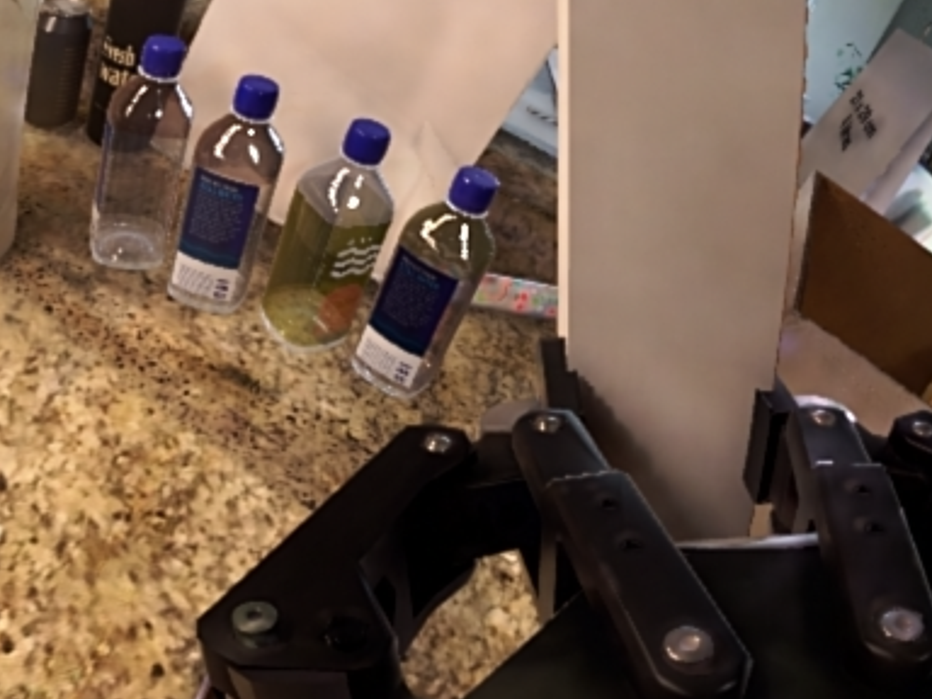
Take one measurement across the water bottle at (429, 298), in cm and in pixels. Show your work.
True size ≈ 6.1 cm
Endpoints: (383, 275), (463, 315)
Size in pixels = √((463 - 383)² + (315 - 275)²) = 89 px
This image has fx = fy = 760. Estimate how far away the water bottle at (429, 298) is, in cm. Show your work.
Depth = focal length · true size / size in pixels = 760 · 6.1 / 89 = 52.1 cm
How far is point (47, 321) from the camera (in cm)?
45.6
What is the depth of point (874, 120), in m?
0.94
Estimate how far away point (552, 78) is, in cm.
94.1
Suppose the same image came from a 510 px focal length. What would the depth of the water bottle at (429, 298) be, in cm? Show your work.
Depth = focal length · true size / size in pixels = 510 · 6.1 / 89 = 35.0 cm
